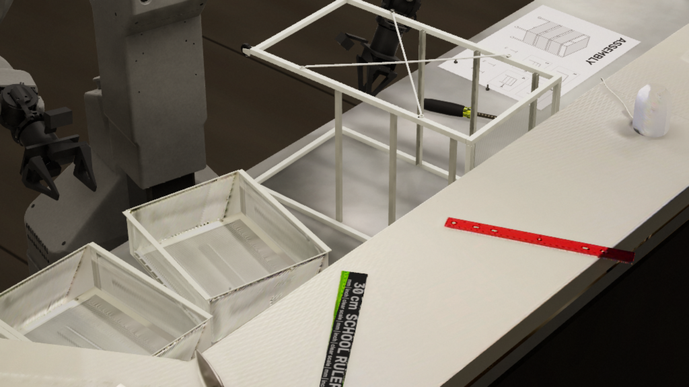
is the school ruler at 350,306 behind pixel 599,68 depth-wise no
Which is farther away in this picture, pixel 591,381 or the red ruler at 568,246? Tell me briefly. The more distant is pixel 591,381.
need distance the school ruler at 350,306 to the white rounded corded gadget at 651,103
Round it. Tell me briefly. Straight line: 0.7m.
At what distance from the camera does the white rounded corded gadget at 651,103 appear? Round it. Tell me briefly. 2.7m or so.
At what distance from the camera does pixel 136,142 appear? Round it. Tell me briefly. The depth is 3.3m.
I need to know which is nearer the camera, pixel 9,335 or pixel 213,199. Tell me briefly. Should be pixel 9,335.
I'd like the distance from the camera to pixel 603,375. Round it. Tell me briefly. I'd estimate 3.1m.
